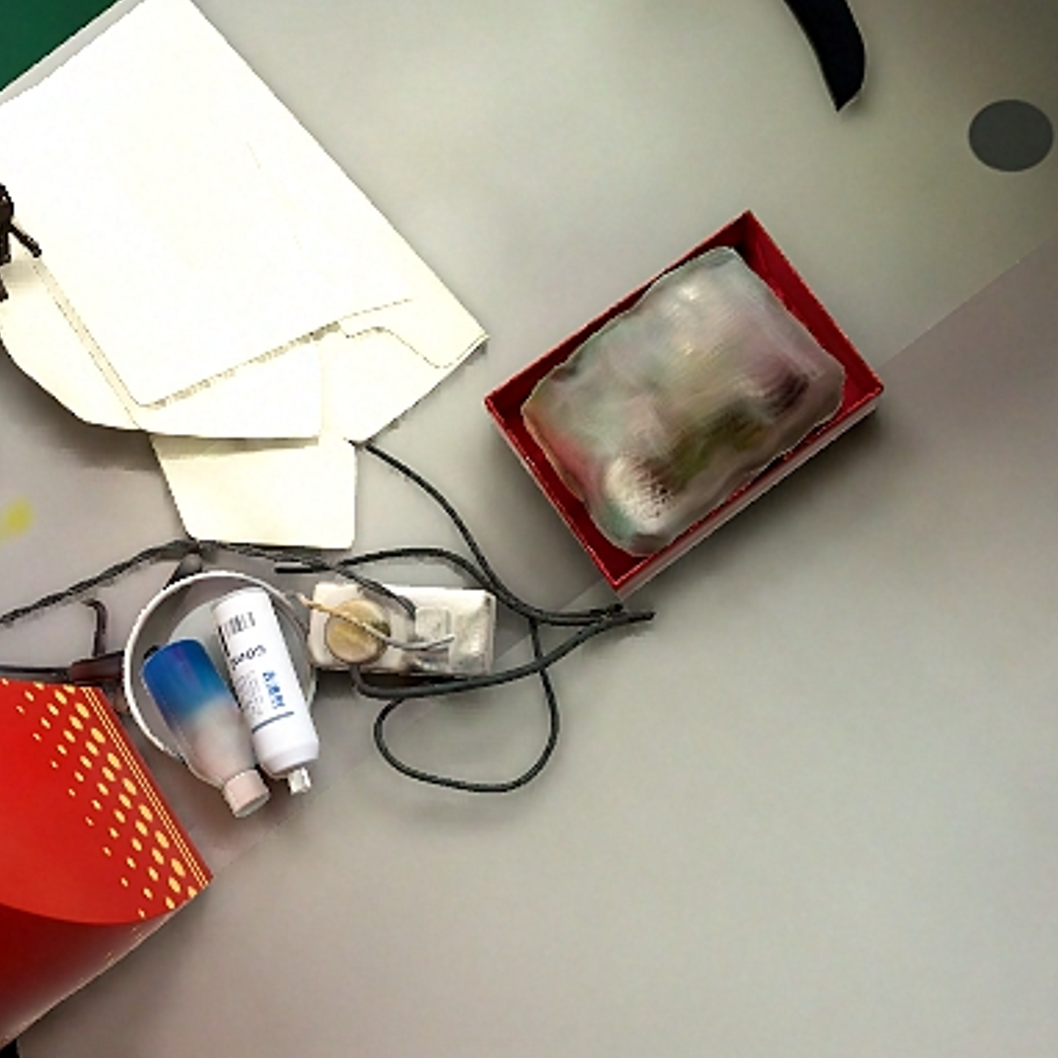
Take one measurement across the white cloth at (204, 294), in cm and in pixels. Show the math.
Real size: about 26.1 cm
Edges: (74, 412), (343, 171)
Apparent size = sqrt((343 - 74)^2 + (412 - 171)^2) = 361 px
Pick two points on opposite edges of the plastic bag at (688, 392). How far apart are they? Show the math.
Real size: about 17.4 cm
Edges: (567, 488), (790, 313)
Apparent size = sqrt((790 - 567)^2 + (488 - 313)^2) = 283 px
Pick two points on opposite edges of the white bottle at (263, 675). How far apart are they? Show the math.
Real size: about 13.5 cm
Edges: (235, 591), (302, 792)
Apparent size = sqrt((302 - 235)^2 + (792 - 591)^2) = 212 px
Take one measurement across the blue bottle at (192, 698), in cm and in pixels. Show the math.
Real size: about 9.7 cm
Edges: (164, 645), (235, 776)
Apparent size = sqrt((235 - 164)^2 + (776 - 645)^2) = 149 px
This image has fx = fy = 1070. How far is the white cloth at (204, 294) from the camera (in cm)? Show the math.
Depth = focal length * real size / apparent size = 1070 * 26.1 / 361 = 77.4 cm
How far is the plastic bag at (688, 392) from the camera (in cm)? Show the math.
Depth = focal length * real size / apparent size = 1070 * 17.4 / 283 = 65.8 cm
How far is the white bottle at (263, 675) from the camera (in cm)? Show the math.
Depth = focal length * real size / apparent size = 1070 * 13.5 / 212 = 68.1 cm
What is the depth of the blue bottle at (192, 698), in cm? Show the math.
Depth = focal length * real size / apparent size = 1070 * 9.7 / 149 = 69.7 cm
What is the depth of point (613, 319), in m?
0.68
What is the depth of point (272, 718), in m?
0.67
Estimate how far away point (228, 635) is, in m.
0.69
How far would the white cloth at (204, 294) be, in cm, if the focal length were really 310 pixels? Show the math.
Depth = focal length * real size / apparent size = 310 * 26.1 / 361 = 22.4 cm
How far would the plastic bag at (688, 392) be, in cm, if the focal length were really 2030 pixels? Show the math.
Depth = focal length * real size / apparent size = 2030 * 17.4 / 283 = 124.8 cm
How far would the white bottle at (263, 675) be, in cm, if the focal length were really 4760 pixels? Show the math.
Depth = focal length * real size / apparent size = 4760 * 13.5 / 212 = 303.1 cm
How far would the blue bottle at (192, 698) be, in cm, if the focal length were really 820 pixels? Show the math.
Depth = focal length * real size / apparent size = 820 * 9.7 / 149 = 53.4 cm
